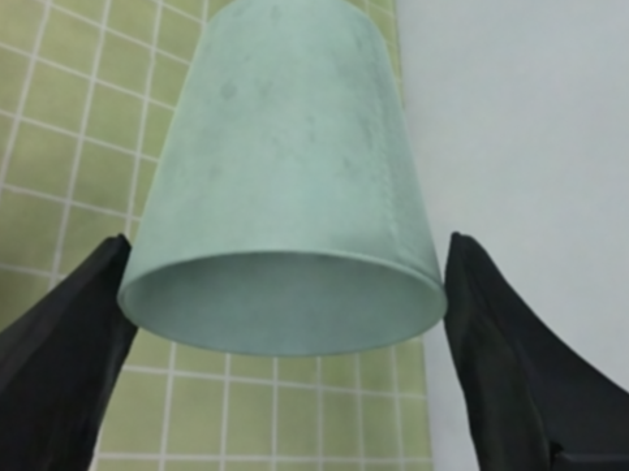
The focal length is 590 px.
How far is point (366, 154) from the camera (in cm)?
12.8
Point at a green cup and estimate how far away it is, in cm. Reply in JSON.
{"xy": [304, 204], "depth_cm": 11.4}
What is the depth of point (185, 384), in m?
0.373
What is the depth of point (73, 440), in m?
0.113
